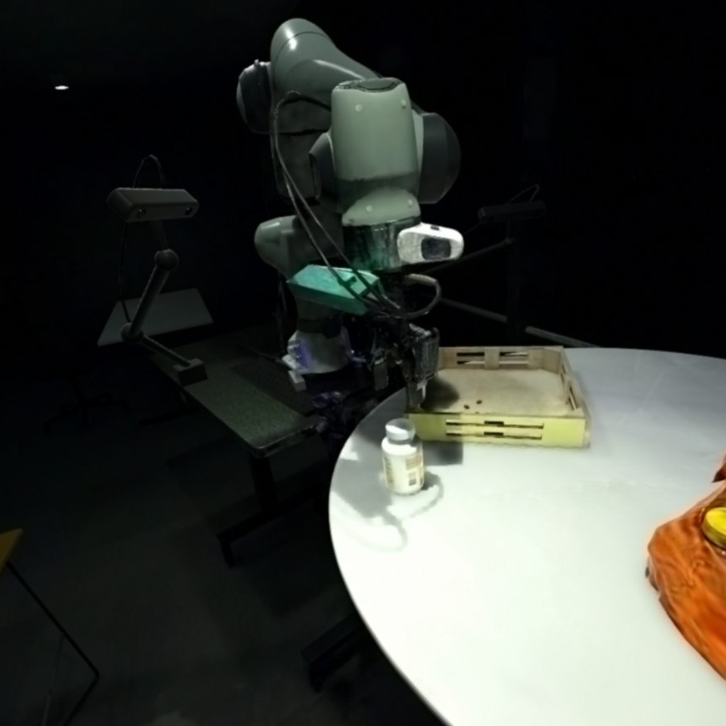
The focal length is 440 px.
[INFO] measured depth of point x=368, y=90: 42.3 centimeters
[INFO] estimated depth of point x=395, y=289: 49.3 centimeters
[INFO] the white container near x=406, y=454 depth: 59.0 centimeters
[INFO] closer to camera (the wooden tray near x=555, y=394 vs point x=426, y=491): point x=426, y=491
[INFO] estimated depth of point x=232, y=361: 146.6 centimeters
[INFO] Distance (the wooden tray near x=555, y=394, the white container near x=406, y=454): 39.5 centimeters
[INFO] point x=421, y=706 depth: 132.1 centimeters
